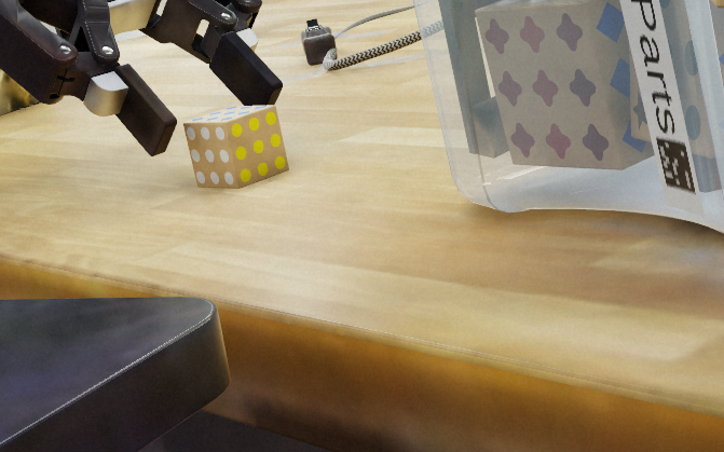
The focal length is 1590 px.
whats closer to the camera the black switch seen at (x=311, y=39) or the point at (x=386, y=262) -> the point at (x=386, y=262)
How far is the point at (x=352, y=252) from the black switch seen at (x=311, y=39)? A rough figure will do. -> 48 cm
From this vantage point, how far off is the point at (x=630, y=300)? A rough figure will do. -> 44 cm
